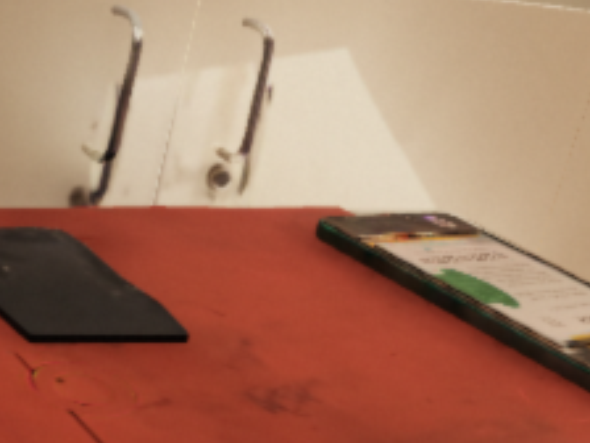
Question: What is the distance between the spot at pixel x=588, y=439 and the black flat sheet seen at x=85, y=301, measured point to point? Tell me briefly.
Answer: approx 14.5cm

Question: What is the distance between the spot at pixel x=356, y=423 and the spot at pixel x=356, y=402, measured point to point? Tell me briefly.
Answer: approx 1.4cm

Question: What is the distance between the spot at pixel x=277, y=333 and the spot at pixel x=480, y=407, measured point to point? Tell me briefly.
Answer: approx 6.1cm

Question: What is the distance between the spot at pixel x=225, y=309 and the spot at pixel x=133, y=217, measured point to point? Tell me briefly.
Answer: approx 7.5cm

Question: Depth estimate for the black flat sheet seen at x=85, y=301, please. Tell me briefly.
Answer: I'd say 39.2cm.

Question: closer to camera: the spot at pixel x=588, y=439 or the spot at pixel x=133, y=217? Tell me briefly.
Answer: Closer: the spot at pixel x=588, y=439

